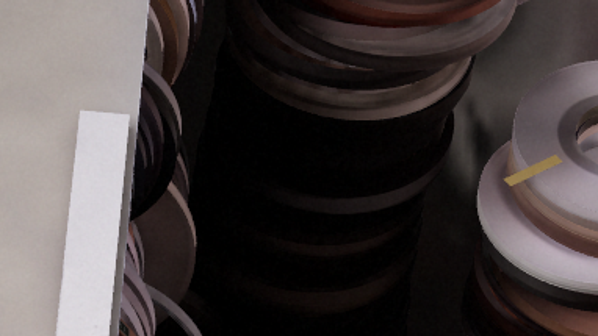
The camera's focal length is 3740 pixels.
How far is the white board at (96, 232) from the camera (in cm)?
425.3
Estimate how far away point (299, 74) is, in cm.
560.6
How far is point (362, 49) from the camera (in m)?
5.436
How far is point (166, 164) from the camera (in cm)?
483.3
